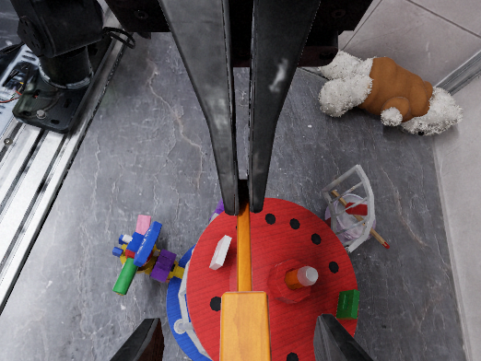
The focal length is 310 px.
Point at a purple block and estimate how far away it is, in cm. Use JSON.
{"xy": [164, 259], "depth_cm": 32.9}
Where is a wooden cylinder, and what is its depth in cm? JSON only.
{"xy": [297, 279], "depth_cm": 23.0}
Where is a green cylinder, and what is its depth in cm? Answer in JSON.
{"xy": [123, 285], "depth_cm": 29.3}
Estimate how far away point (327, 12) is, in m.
0.124
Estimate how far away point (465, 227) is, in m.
0.638
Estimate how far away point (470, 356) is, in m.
0.562
